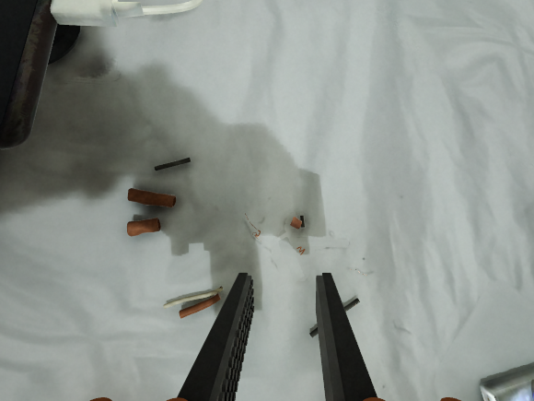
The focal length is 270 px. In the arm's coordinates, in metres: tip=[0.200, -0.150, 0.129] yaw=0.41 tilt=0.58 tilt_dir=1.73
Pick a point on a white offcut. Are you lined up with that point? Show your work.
White offcut: pixel (186, 300)
Where the gripper would land: (277, 290)
Gap right in the image ≈ -0.053 m
Gap up in the image ≈ -0.004 m
Image right, in the arm's axes = (cos(yaw), sin(yaw)) = (cos(0.41), sin(0.41)) = (0.917, 0.399)
Image up, in the arm's axes = (-sin(yaw), cos(yaw)) = (-0.399, 0.917)
Move = gap right · image right + gap up · image up = -0.053 · (0.917, 0.399) + (-0.004) · (-0.399, 0.917) = (-0.047, -0.025) m
Target = tip + move = (0.200, -0.150) + (-0.047, -0.025) = (0.153, -0.175) m
Length of the move = √((-0.047)² + (-0.025)²) = 0.053 m
Lined up (within 0.02 m)? 0.053 ≥ 0.02, so no
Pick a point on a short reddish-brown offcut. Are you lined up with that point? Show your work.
Short reddish-brown offcut: pixel (131, 225)
Where the gripper would land: (277, 290)
Gap right in the image ≈ -0.088 m
Gap up in the image ≈ 0.037 m
Image right, in the arm's axes = (cos(yaw), sin(yaw)) = (cos(0.41), sin(0.41)) = (0.917, 0.399)
Image up, in the arm's axes = (-sin(yaw), cos(yaw)) = (-0.399, 0.917)
Move = gap right · image right + gap up · image up = -0.088 · (0.917, 0.399) + 0.037 · (-0.399, 0.917) = (-0.095, -0.001) m
Target = tip + move = (0.200, -0.150) + (-0.095, -0.001) = (0.105, -0.151) m
Length of the move = √((-0.095)² + (-0.001)²) = 0.095 m
Lined up (within 0.02 m)? 0.095 ≥ 0.02, so no
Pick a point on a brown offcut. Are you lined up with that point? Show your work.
Brown offcut: pixel (183, 313)
Where the gripper would land: (277, 290)
Gap right in the image ≈ -0.054 m
Gap up in the image ≈ -0.011 m
Image right, in the arm's axes = (cos(yaw), sin(yaw)) = (cos(0.41), sin(0.41)) = (0.917, 0.399)
Image up, in the arm's axes = (-sin(yaw), cos(yaw)) = (-0.399, 0.917)
Move = gap right · image right + gap up · image up = -0.054 · (0.917, 0.399) + (-0.011) · (-0.399, 0.917) = (-0.045, -0.032) m
Target = tip + move = (0.200, -0.150) + (-0.045, -0.032) = (0.155, -0.182) m
Length of the move = √((-0.045)² + (-0.032)²) = 0.055 m
Lined up (within 0.02 m)? 0.055 ≥ 0.02, so no
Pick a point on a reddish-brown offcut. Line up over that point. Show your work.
Reddish-brown offcut: pixel (150, 199)
Where the gripper would land: (277, 290)
Gap right in the image ≈ -0.081 m
Gap up in the image ≈ 0.054 m
Image right, in the arm's axes = (cos(yaw), sin(yaw)) = (cos(0.41), sin(0.41)) = (0.917, 0.399)
Image up, in the arm's axes = (-sin(yaw), cos(yaw)) = (-0.399, 0.917)
Move = gap right · image right + gap up · image up = -0.081 · (0.917, 0.399) + 0.054 · (-0.399, 0.917) = (-0.096, 0.017) m
Target = tip + move = (0.200, -0.150) + (-0.096, 0.017) = (0.104, -0.133) m
Length of the move = √((-0.096)² + 0.017²) = 0.097 m
Lined up already (within 0.02 m)? 0.097 ≥ 0.02, so no
